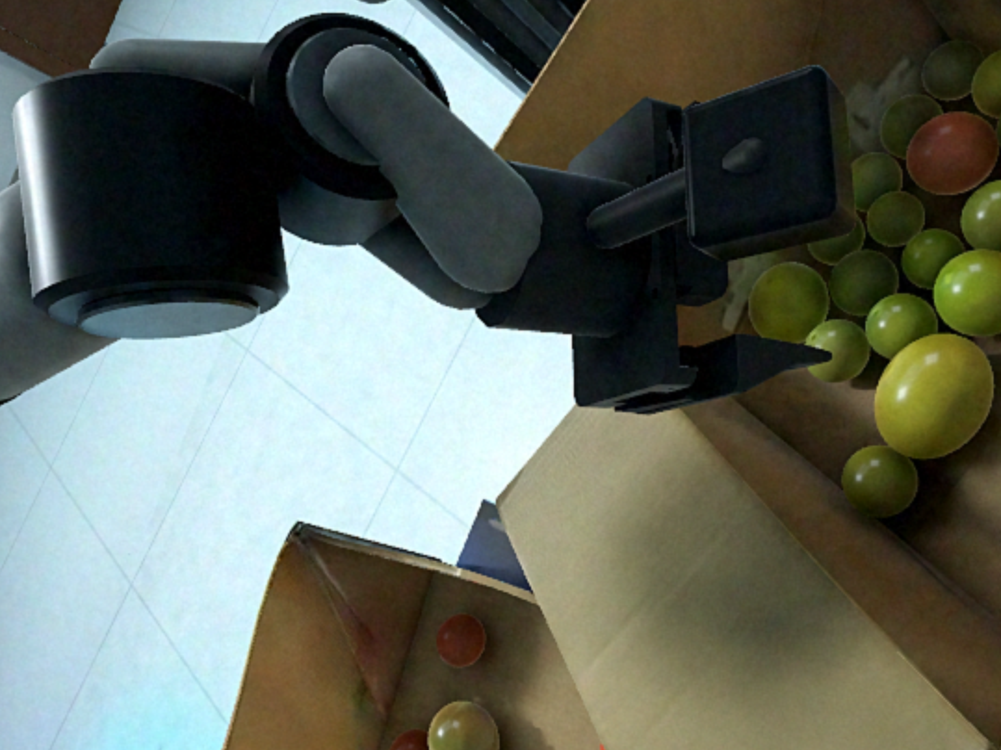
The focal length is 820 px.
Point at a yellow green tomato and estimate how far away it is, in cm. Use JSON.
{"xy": [927, 396], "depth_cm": 39.4}
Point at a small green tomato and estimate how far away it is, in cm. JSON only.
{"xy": [871, 470], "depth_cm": 41.8}
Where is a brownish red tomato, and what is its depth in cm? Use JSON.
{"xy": [972, 140], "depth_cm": 43.8}
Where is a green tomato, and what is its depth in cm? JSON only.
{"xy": [972, 305], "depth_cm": 40.6}
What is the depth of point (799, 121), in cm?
21.2
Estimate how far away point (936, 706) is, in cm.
28.3
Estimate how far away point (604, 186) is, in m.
0.281
